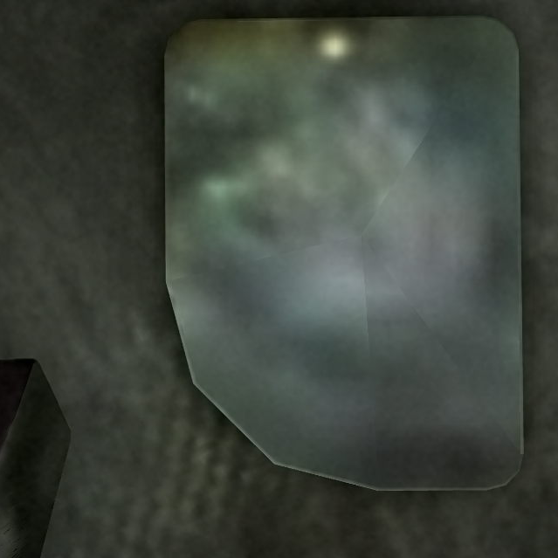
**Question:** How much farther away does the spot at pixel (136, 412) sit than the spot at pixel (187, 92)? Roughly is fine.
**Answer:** 2 cm

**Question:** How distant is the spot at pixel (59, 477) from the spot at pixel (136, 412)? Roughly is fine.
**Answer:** 4 cm

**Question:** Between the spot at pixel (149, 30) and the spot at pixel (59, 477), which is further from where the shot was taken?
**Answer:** the spot at pixel (149, 30)

